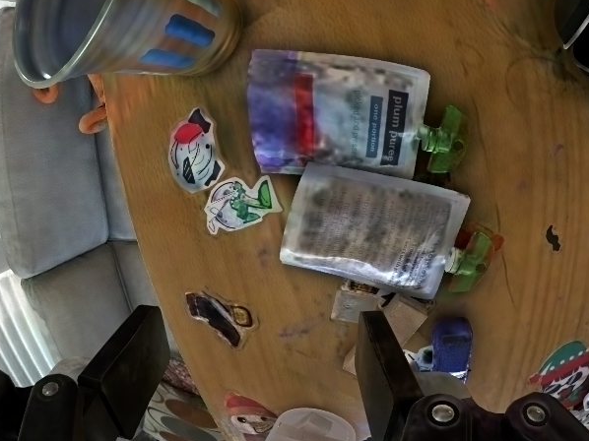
Is the food pouch at pixel (389, 236) more than 78 millimeters from where the picture was taken? (yes/no)
yes

Please determine how far apart the food pouch at pixel (389, 236) and the blue toy car at pixel (455, 331) are. Use mm. Leave out the unit.
86

Say which is nearer to the lens: the surface at (434, 305) or the surface at (306, 363).
surface at (434, 305)

What's the depth of the blue toy car at pixel (455, 331) in this frame in mm? Leave out the unit.
183

distance from the surface at (489, 148) to the surface at (34, 128) in mm? Leave out the unit.
1071

